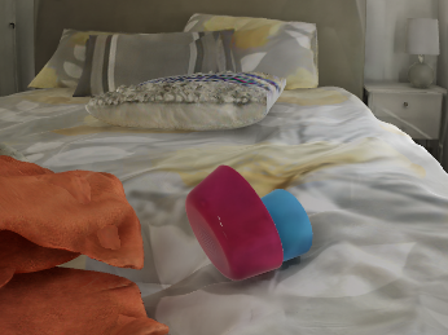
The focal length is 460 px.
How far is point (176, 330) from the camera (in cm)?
39.4
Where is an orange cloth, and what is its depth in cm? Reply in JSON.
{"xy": [8, 324], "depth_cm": 29.7}
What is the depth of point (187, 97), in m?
1.03
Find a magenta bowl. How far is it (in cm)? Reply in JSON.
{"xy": [224, 214], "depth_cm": 39.6}
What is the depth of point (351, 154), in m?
0.79
